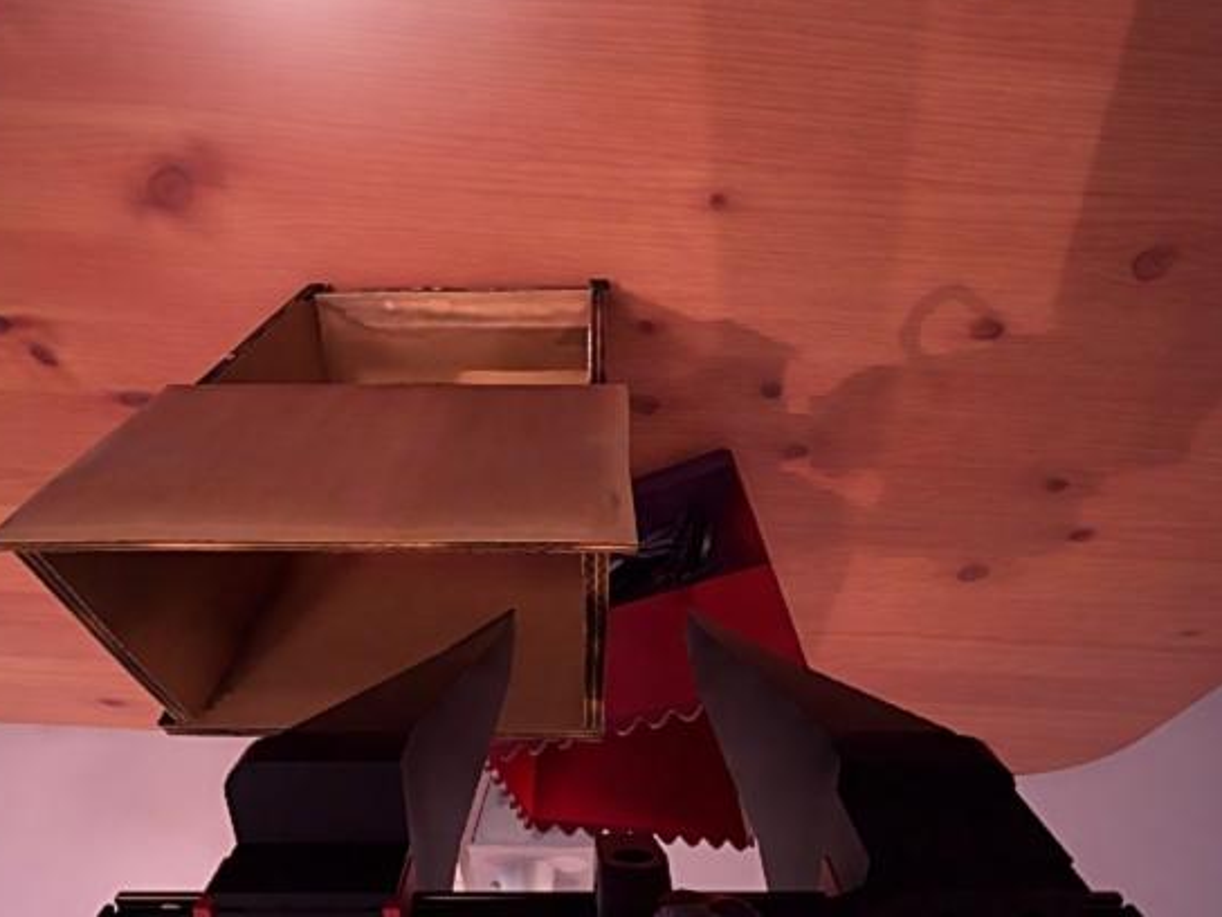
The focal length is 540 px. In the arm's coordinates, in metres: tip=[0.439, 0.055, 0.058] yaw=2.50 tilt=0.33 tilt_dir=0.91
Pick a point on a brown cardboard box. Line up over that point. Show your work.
Brown cardboard box: pixel (239, 585)
Spot straight below the gripper: (593, 377)
Gap right in the image ≈ -0.140 m
Gap up in the image ≈ -0.030 m
Image right, in the arm's axes = (cos(yaw), sin(yaw)) = (cos(2.50), sin(2.50)) = (-0.801, 0.598)
Image up, in the arm's axes = (-sin(yaw), cos(yaw)) = (-0.598, -0.801)
Move = gap right · image right + gap up · image up = -0.140 · (-0.801, 0.598) + (-0.030) · (-0.598, -0.801) = (0.130, -0.060) m
New position = tip + move = (0.439, 0.055) + (0.130, -0.060) = (0.569, -0.005) m
Length of the move = √(0.130² + (-0.060)²) = 0.143 m
Lined up to begin with (within 0.02 m)? 0.143 ≥ 0.02, so no
